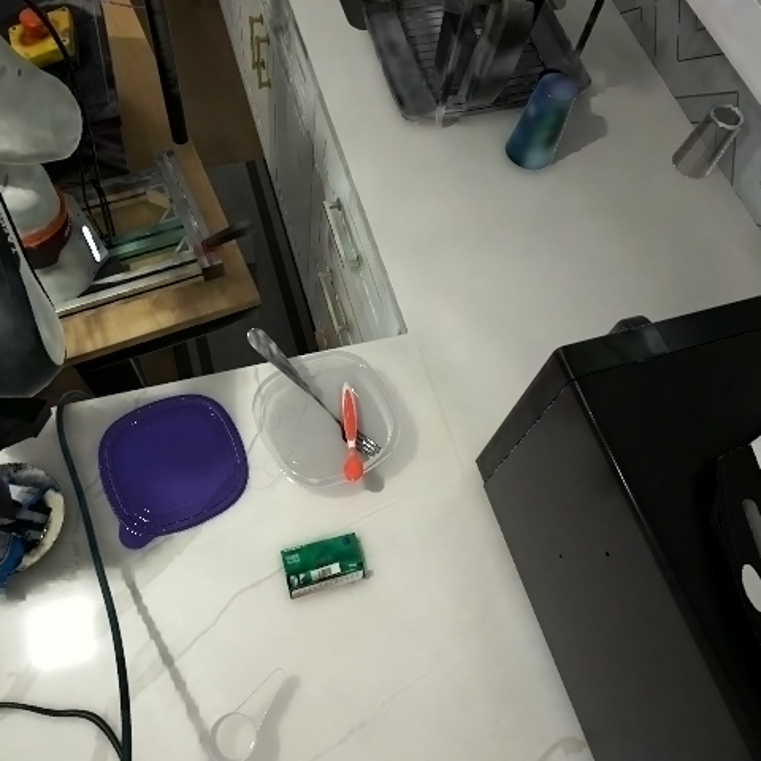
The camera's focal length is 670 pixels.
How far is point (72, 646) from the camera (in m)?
0.740
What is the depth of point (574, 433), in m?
0.590
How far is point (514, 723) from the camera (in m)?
0.750
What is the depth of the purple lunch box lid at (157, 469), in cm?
79.8
